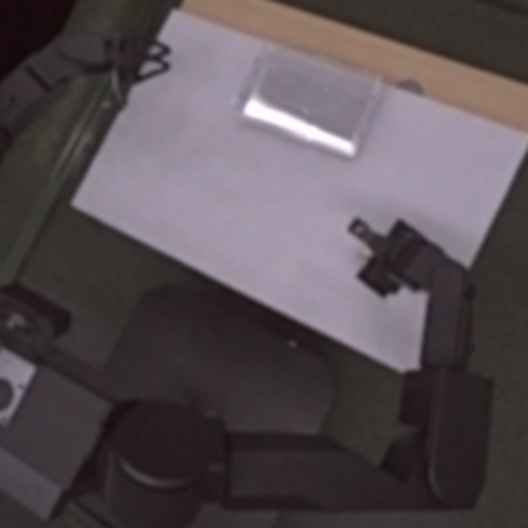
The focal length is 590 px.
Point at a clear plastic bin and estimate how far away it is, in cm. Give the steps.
Position in the image: (346, 94)
Opposite edges: (292, 140), (321, 55)
Size in pixels = sqrt((321 - 292)^2 + (140 - 55)^2) = 90 px
Actual size: about 17.1 cm
Distance from the camera = focal length * actual size / size in pixels = 590 * 17.1 / 90 = 112.1 cm
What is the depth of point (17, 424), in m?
0.689
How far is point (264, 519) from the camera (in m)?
1.491
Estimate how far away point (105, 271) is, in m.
1.978
